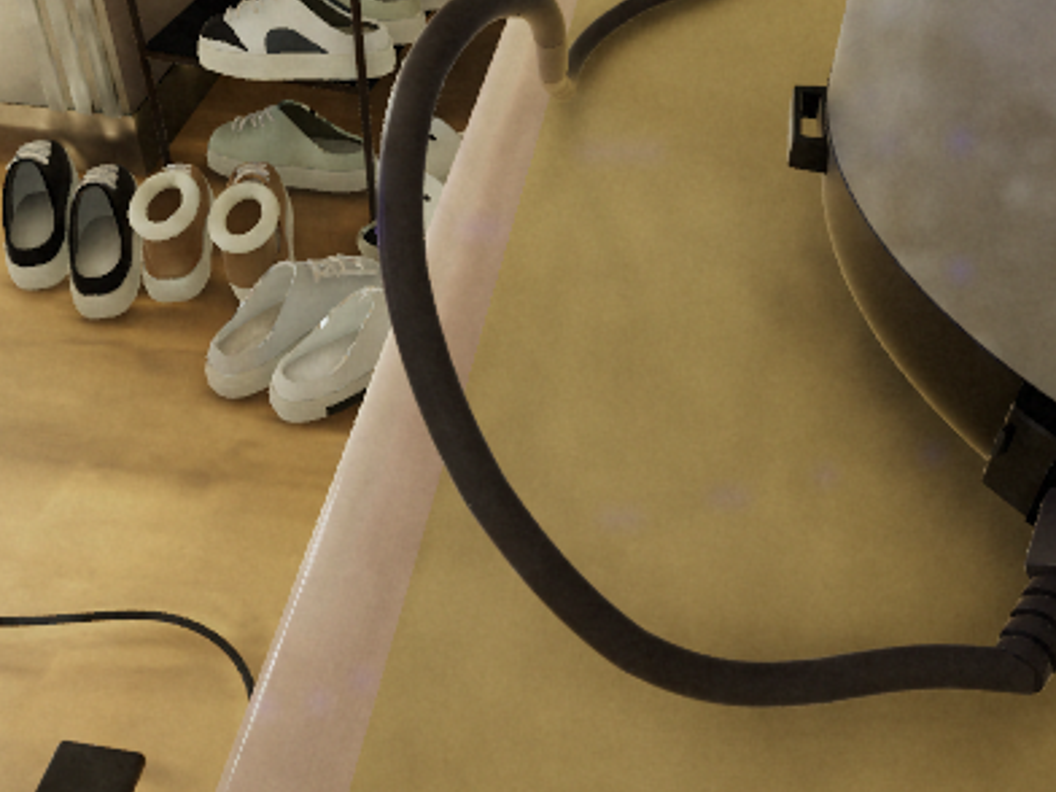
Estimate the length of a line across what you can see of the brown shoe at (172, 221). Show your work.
Actual size: about 17.2 cm
Edge pixels: (172, 165), (172, 301)
Size in pixels = 301 - 165 = 136 px
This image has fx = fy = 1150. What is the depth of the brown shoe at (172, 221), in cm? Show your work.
Distance = focal length * actual size / size in pixels = 1150 * 17.2 / 136 = 145.4 cm
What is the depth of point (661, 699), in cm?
21.9
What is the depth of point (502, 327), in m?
0.297
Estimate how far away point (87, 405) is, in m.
1.311
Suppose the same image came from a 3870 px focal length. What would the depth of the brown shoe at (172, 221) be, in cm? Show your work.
Distance = focal length * actual size / size in pixels = 3870 * 17.2 / 136 = 489.4 cm
